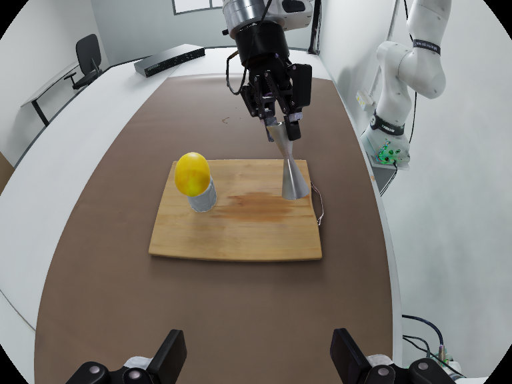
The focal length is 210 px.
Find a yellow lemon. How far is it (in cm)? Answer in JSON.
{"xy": [195, 179], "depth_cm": 31.6}
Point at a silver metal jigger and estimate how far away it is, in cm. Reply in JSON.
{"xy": [295, 186], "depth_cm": 31.1}
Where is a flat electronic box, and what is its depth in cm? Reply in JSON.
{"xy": [153, 67], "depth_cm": 85.7}
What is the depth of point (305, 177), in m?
0.451
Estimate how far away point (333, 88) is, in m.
0.755
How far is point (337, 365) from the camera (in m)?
0.076
